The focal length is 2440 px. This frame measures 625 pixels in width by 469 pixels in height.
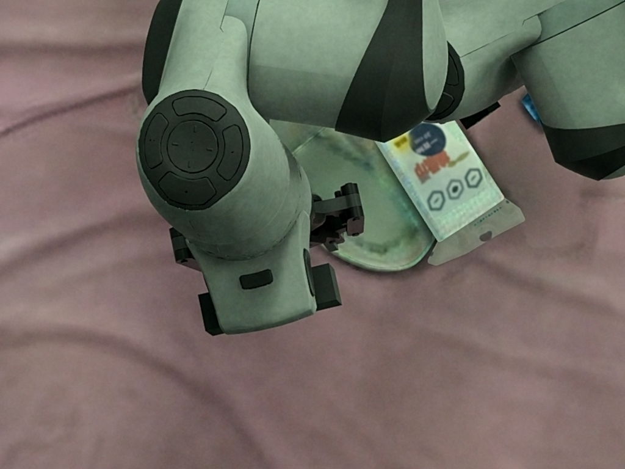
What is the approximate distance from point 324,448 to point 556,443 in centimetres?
20.0

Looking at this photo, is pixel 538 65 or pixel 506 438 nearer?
pixel 538 65

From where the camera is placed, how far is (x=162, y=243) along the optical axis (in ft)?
6.658

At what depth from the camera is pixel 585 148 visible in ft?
5.649

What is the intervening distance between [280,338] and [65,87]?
10.86 inches

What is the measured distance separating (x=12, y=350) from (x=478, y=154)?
1.416 ft

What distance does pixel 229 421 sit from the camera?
201.7 centimetres

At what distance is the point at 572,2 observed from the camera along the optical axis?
1706 millimetres

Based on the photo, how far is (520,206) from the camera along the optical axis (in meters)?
2.089

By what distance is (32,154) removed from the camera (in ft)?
6.632

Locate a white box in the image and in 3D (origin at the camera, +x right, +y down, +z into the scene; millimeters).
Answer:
[456, 171], at (122, -54, 2067)

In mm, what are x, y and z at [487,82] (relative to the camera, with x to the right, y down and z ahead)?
(125, -109, 1737)

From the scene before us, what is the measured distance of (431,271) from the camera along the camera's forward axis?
6.780 feet

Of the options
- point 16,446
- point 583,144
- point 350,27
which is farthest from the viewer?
point 16,446

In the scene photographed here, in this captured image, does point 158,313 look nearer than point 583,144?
No

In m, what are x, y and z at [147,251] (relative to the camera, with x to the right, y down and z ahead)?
(-0.137, 0.014, 2.026)

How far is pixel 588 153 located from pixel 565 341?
0.387 m

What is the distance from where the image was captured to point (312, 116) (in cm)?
151.2
